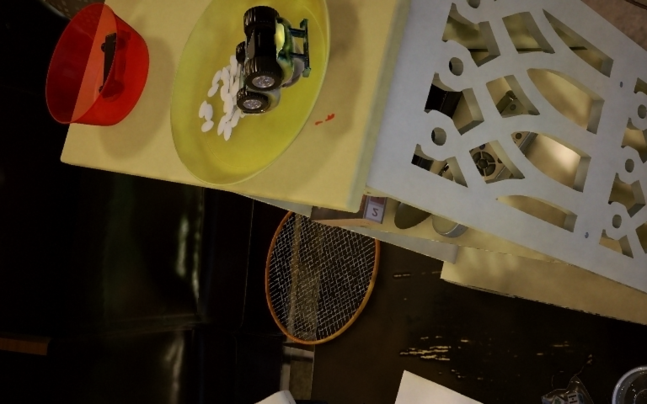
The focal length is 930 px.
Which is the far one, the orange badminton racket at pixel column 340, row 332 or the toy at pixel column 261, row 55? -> the orange badminton racket
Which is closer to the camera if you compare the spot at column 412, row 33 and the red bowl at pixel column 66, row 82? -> the spot at column 412, row 33
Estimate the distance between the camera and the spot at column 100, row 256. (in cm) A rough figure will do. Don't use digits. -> two hundred twenty-two centimetres
